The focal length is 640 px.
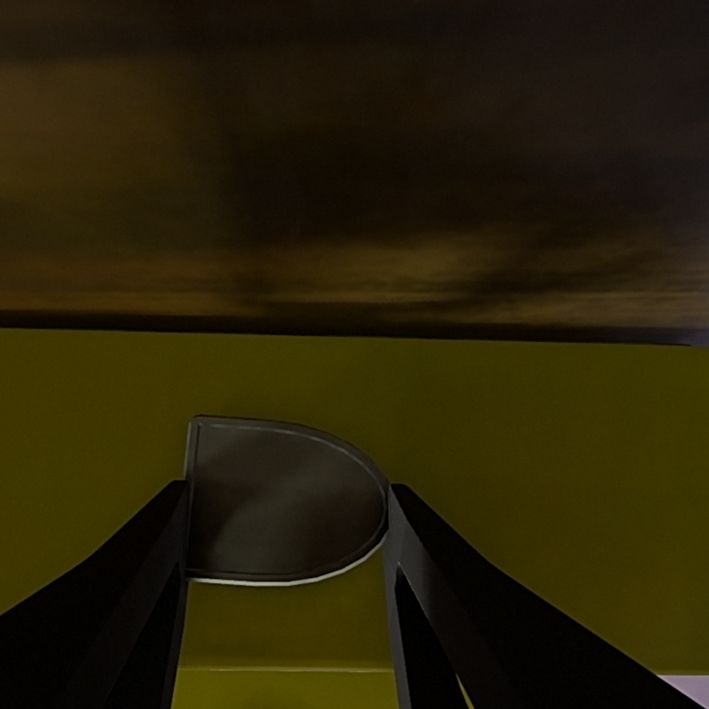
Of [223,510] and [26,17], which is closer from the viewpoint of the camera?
[26,17]

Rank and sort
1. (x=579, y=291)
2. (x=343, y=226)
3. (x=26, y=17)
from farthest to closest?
(x=579, y=291), (x=343, y=226), (x=26, y=17)

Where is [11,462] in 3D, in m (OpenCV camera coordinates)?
(-0.066, 0.021, 0.117)

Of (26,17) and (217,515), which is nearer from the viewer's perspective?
(26,17)

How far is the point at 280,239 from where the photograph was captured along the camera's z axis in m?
0.102

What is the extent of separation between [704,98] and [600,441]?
2.87 inches

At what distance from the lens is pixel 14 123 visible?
74 mm

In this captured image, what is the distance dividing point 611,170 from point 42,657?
0.284ft

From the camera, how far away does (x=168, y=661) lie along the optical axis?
0.307 ft

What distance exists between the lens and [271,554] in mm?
110

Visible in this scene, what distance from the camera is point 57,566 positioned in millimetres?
112

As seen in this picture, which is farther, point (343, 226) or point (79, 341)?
point (79, 341)

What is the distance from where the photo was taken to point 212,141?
0.079m

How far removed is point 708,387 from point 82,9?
0.131 metres

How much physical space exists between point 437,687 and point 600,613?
0.042 meters

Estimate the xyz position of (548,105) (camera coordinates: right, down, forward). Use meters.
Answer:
(0.021, -0.027, 0.075)

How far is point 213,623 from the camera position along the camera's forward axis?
0.367 feet

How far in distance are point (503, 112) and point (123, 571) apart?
6.9 cm

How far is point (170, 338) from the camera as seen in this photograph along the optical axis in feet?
0.421

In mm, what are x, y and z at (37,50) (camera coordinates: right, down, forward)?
(-32, -30, 65)

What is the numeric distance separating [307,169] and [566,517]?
8.4 cm

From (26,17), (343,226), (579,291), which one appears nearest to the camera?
(26,17)

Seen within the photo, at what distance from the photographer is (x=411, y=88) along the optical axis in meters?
0.072
